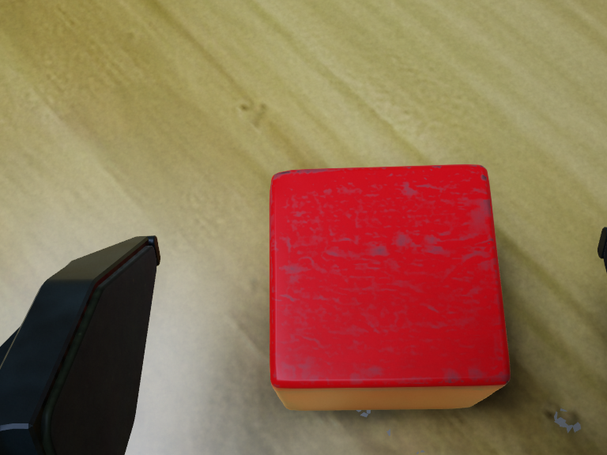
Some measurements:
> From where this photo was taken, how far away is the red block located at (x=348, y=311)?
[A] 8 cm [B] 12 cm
B
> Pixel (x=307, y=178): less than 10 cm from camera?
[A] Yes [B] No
B
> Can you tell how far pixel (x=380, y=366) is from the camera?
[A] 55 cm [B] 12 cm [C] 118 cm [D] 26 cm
B
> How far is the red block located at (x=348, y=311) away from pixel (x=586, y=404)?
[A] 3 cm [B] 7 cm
B
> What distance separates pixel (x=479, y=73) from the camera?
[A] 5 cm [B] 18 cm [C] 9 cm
B
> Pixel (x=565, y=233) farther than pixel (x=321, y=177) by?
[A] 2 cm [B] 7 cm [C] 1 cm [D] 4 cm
D
